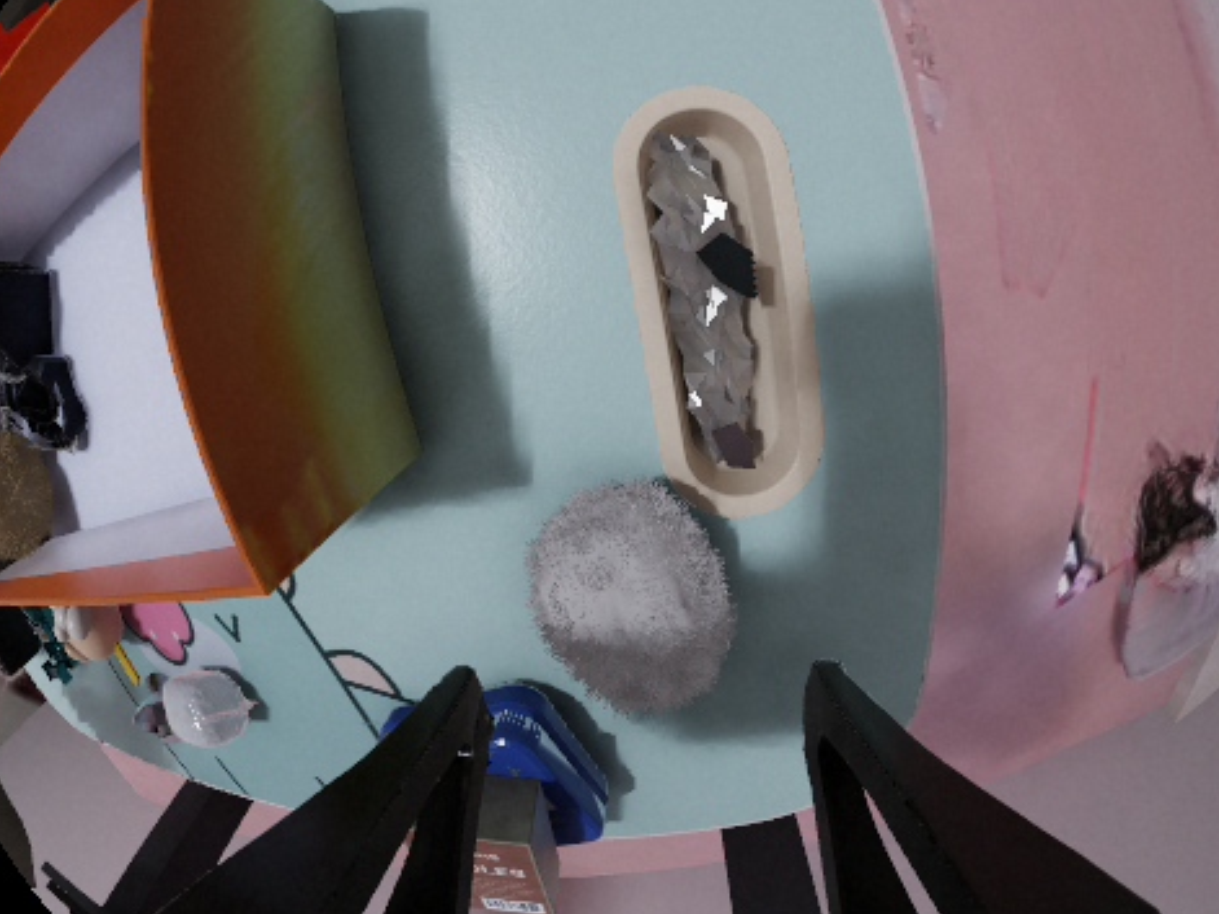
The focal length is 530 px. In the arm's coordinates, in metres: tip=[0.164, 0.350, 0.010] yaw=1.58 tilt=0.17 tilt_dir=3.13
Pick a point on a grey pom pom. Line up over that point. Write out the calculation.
Grey pom pom: at (663, 646)
Where the gripper would land: (643, 662)
Offset right in the picture ≈ 0.004 m
Offset up in the picture ≈ 0.004 m
Picture right, in the arm's axes = (cos(yaw), sin(yaw)) = (cos(1.58), sin(1.58)) = (-0.009, 1.000)
Picture up, in the arm's axes = (-sin(yaw), cos(yaw)) = (-1.000, -0.009)
Move = offset right × picture right + offset up × picture up = 0.004 × (-0.009, 1.000) + 0.004 × (-1.000, -0.009) = (-0.004, 0.004) m
Goal = tip + move = (0.164, 0.350) + (-0.004, 0.004) = (0.160, 0.354) m
Length of the move = √((-0.004)² + 0.004²) = 0.006 m
Lined up to begin with (within 0.02 m)? 0.006 < 0.02, so yes
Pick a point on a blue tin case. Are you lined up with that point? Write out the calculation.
Blue tin case: at (503, 702)
Where the gripper would land: (643, 662)
Offset right in the picture ≈ -0.041 m
Offset up in the picture ≈ -0.042 m
Picture right, in the arm's axes = (cos(yaw), sin(yaw)) = (cos(1.58), sin(1.58)) = (-0.009, 1.000)
Picture up, in the arm's axes = (-sin(yaw), cos(yaw)) = (-1.000, -0.009)
Move = offset right × picture right + offset up × picture up = -0.041 × (-0.009, 1.000) + (-0.042) × (-1.000, -0.009) = (0.042, -0.041) m
Goal = tip + move = (0.164, 0.350) + (0.042, -0.041) = (0.206, 0.309) m
Length of the move = √(0.042² + (-0.041)²) = 0.059 m
Lined up (within 0.02 m)? 0.059 ≥ 0.02, so no
